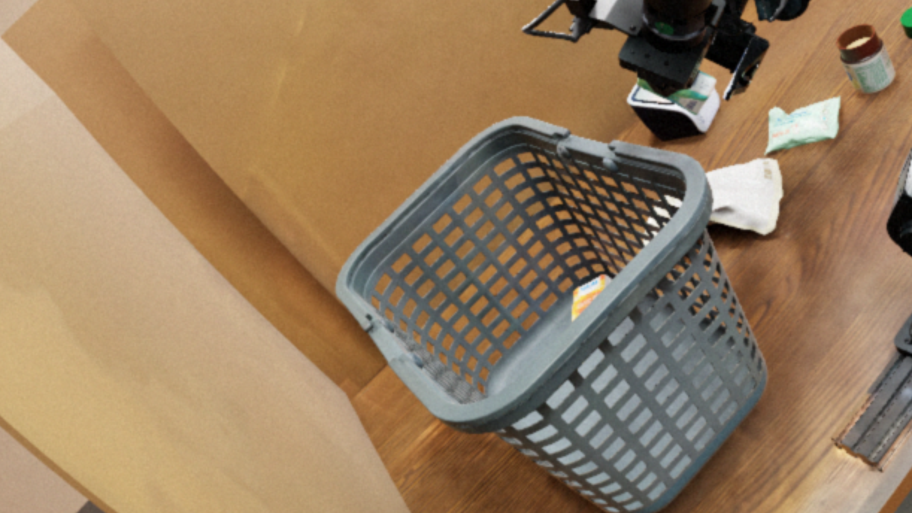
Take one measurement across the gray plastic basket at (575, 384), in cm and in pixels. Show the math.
Physical span ≈ 27.5 cm
Opposite edges: (458, 430), (708, 180)
Apparent span = sqrt((708 - 458)^2 + (430 - 180)^2) = 354 px
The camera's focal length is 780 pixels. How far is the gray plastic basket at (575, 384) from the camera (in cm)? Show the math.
Distance = focal length * physical span / apparent span = 780 * 27.5 / 354 = 60.6 cm
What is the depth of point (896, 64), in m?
1.068
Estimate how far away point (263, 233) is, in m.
1.221
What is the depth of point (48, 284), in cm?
50.3
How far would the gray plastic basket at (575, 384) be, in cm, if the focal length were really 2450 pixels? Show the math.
Distance = focal length * physical span / apparent span = 2450 * 27.5 / 354 = 190.3 cm
